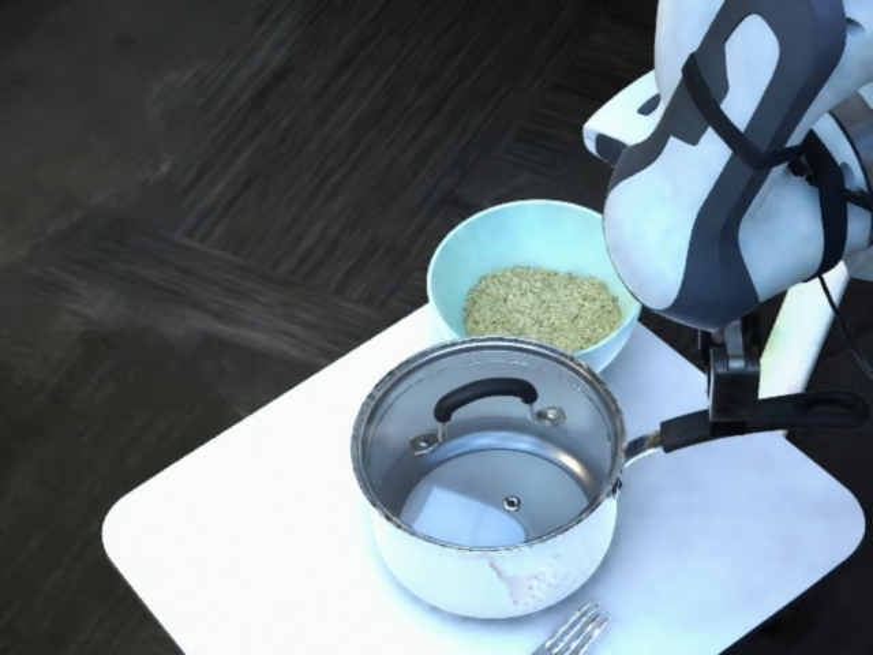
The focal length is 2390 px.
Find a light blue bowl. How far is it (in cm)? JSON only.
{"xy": [520, 244], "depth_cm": 170.2}
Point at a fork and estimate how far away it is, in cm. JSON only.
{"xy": [549, 642], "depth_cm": 152.4}
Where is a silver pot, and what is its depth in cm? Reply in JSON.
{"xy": [489, 595], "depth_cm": 150.5}
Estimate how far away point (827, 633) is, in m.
2.258
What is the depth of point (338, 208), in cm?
267.9
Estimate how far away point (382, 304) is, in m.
2.577
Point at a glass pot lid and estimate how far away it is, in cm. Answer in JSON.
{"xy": [453, 457], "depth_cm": 149.3}
